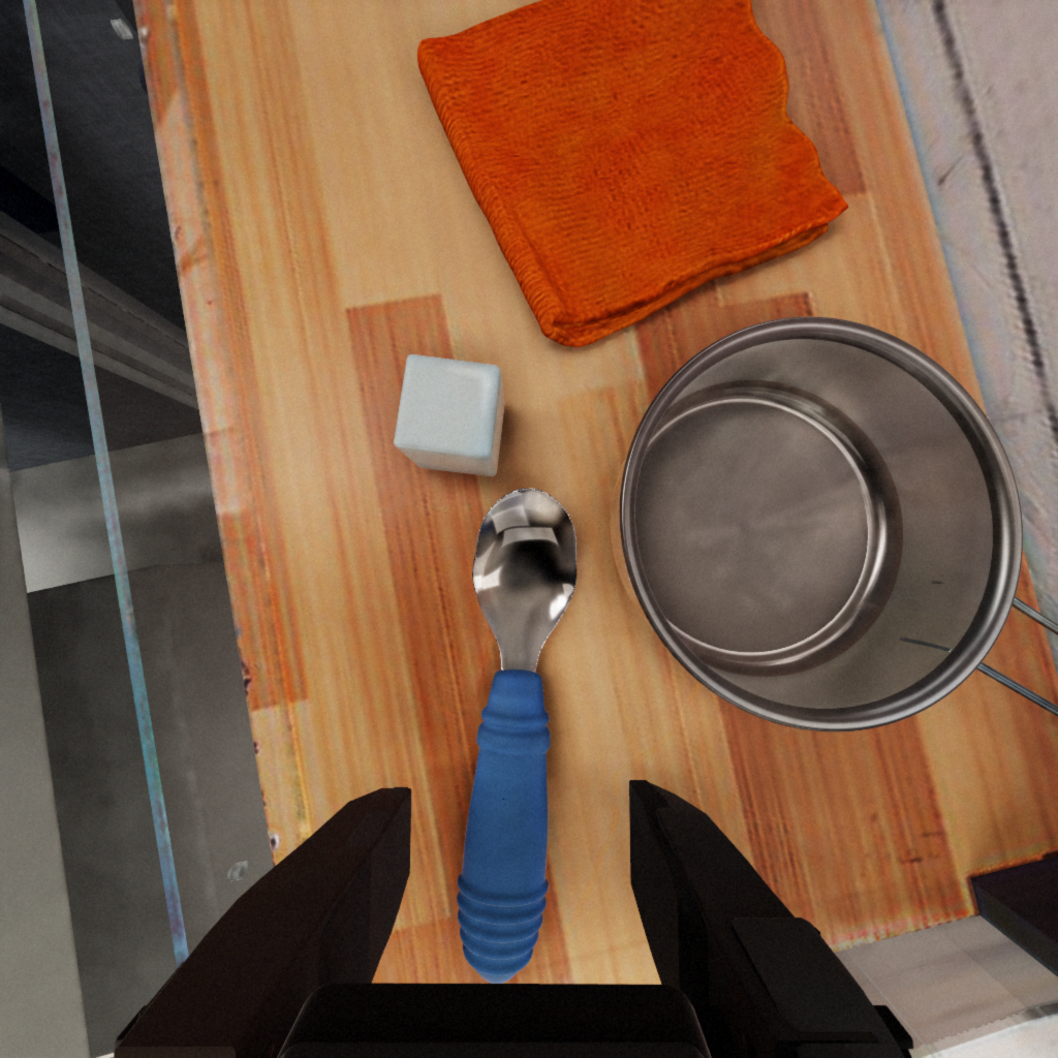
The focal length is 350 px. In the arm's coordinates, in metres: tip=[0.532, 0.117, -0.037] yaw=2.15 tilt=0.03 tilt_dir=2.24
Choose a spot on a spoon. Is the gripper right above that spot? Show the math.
Spoon: at (510, 757)
Where the gripper would land: (519, 809)
Gap right in the image ≈ -0.003 m
Gap up in the image ≈ 0.012 m
Image right, in the arm's axes = (cos(yaw), sin(yaw)) = (cos(2.15), sin(2.15)) = (-0.547, 0.837)
Image up, in the arm's axes = (-sin(yaw), cos(yaw)) = (-0.837, -0.547)
Move = gap right × image right + gap up × image up = -0.003 × (-0.547, 0.837) + 0.012 × (-0.837, -0.547) = (-0.008, -0.009) m
New position = tip + move = (0.532, 0.117) + (-0.008, -0.009) = (0.524, 0.108) m
Distance to move = √((-0.008)² + (-0.009)²) = 0.012 m
Lined up (within 0.02 m)? 0.012 < 0.02, so yes
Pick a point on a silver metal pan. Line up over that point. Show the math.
Silver metal pan: at (834, 514)
Where the gripper would land: (519, 809)
Gap right in the image ≈ 0.101 m
Gap up in the image ≈ 0.079 m
Image right, in the arm's axes = (cos(yaw), sin(yaw)) = (cos(2.15), sin(2.15)) = (-0.547, 0.837)
Image up, in the arm's axes = (-sin(yaw), cos(yaw)) = (-0.837, -0.547)
Move = gap right × image right + gap up × image up = 0.101 × (-0.547, 0.837) + 0.079 × (-0.837, -0.547) = (-0.121, 0.041) m
New position = tip + move = (0.532, 0.117) + (-0.121, 0.041) = (0.411, 0.158) m
Distance to move = √((-0.121)² + 0.041²) = 0.128 m
Already lined up (within 0.02 m)? 0.128 ≥ 0.02, so no
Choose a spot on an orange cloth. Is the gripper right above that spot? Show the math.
Orange cloth: at (559, 150)
Where the gripper would land: (519, 809)
Gap right in the image ≈ 0.012 m
Gap up in the image ≈ 0.194 m
Image right, in the arm's axes = (cos(yaw), sin(yaw)) = (cos(2.15), sin(2.15)) = (-0.547, 0.837)
Image up, in the arm's axes = (-sin(yaw), cos(yaw)) = (-0.837, -0.547)
Move = gap right × image right + gap up × image up = 0.012 × (-0.547, 0.837) + 0.194 × (-0.837, -0.547) = (-0.169, -0.096) m
New position = tip + move = (0.532, 0.117) + (-0.169, -0.096) = (0.363, 0.021) m
Distance to move = √((-0.169)² + (-0.096)²) = 0.194 m
Lined up (within 0.02 m)? 0.194 ≥ 0.02, so no
